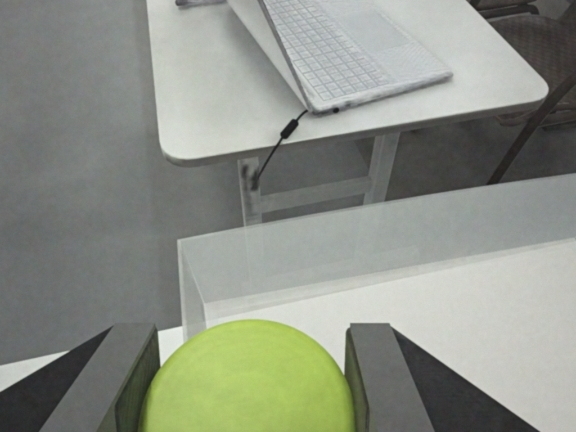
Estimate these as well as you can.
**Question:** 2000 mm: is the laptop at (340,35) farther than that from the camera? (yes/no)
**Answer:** No.

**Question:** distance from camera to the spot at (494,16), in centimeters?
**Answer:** 148.9

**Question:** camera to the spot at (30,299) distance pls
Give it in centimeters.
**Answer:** 128.0

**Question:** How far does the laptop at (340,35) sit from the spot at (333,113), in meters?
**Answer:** 0.195

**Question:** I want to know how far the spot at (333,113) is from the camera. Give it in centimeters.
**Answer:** 70.5

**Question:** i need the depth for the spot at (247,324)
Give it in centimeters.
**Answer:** 7.3

